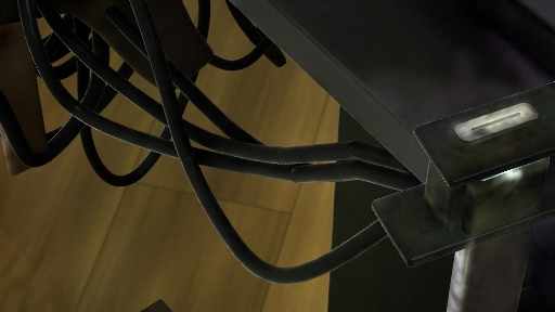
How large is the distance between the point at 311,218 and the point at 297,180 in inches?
31.81

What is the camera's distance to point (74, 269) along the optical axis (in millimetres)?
1231

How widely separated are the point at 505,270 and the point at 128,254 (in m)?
0.937

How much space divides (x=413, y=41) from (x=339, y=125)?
18.8 cm

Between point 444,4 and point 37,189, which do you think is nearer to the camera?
point 444,4

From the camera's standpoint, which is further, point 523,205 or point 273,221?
point 273,221

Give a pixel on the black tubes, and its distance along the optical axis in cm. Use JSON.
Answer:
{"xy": [396, 180], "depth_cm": 40.7}

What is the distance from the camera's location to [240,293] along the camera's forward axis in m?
1.213

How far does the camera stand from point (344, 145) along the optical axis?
429mm

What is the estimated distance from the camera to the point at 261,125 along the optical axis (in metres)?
1.332

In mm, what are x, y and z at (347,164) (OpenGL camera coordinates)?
(21, -2, -428)

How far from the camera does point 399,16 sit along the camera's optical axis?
1.231 ft

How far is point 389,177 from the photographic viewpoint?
1.344 feet

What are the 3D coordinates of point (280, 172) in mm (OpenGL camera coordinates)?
(1, -5, -465)

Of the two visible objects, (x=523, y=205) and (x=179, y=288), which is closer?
(x=523, y=205)

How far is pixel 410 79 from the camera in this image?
36.1 cm

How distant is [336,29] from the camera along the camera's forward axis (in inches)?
14.67

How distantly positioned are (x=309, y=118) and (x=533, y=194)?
40.76 inches
